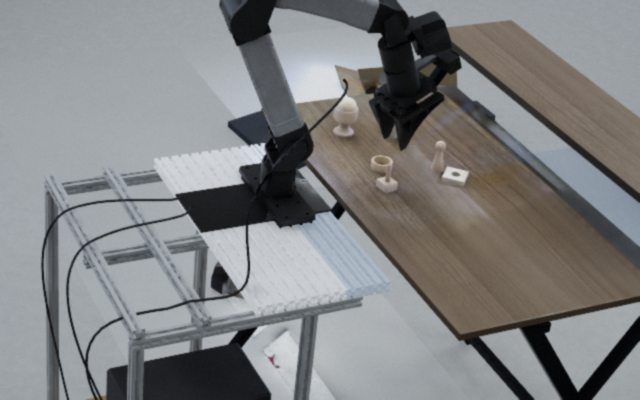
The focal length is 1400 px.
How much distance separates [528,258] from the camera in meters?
2.41

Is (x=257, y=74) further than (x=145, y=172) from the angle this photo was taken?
No

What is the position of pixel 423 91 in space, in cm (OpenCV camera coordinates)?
(18.2, -19.1, 245.9)

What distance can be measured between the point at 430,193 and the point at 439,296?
33.4cm

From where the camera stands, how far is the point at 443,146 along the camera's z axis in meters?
2.62

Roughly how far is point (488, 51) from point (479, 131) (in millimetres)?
164

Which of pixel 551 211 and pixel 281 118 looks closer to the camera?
pixel 281 118

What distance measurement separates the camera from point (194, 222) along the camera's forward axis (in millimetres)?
2423

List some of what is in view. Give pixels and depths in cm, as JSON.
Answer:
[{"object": "light wooden egg cup", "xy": [339, 115], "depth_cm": 270.7}, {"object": "light wooden peg doll", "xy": [437, 167], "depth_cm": 264.2}]

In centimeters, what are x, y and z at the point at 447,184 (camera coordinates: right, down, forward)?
(23.8, -2.9, 261.0)

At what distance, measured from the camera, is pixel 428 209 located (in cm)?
252.5

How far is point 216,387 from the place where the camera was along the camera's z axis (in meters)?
2.42

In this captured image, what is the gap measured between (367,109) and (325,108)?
0.284 ft

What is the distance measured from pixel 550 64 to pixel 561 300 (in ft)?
2.14

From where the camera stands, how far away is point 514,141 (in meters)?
2.79

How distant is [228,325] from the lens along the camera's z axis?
2221mm

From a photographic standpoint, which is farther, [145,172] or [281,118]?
[145,172]

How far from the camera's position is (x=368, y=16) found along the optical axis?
7.671 feet
